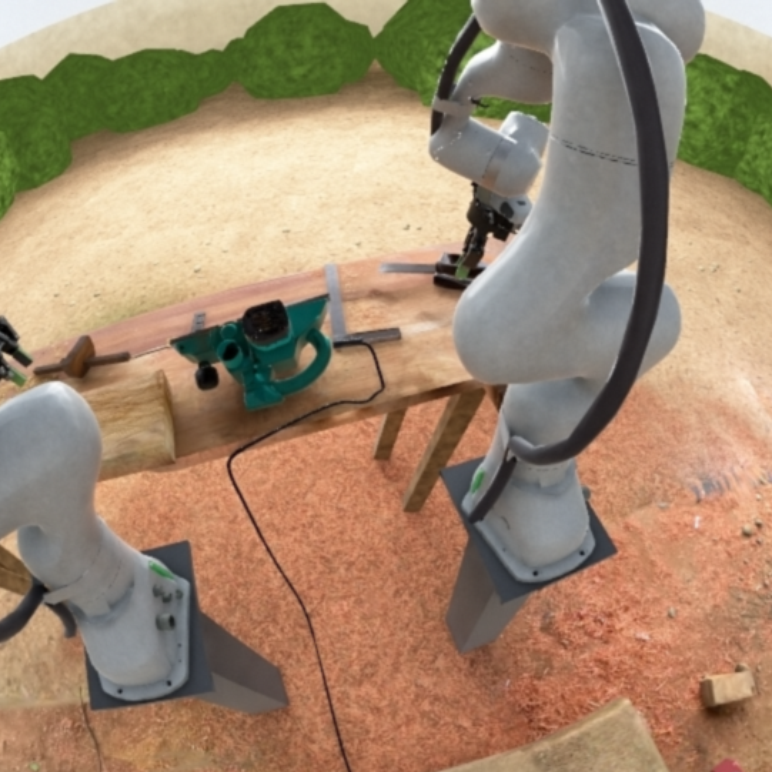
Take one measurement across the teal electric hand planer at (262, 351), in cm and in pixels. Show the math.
Real size ≈ 17.0 cm
Endpoints: (246, 311), (283, 402)
Apparent size = sqrt((283 - 246)^2 + (402 - 311)^2) = 98 px
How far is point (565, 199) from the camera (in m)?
0.347
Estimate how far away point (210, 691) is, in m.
0.519
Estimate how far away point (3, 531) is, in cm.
32.1
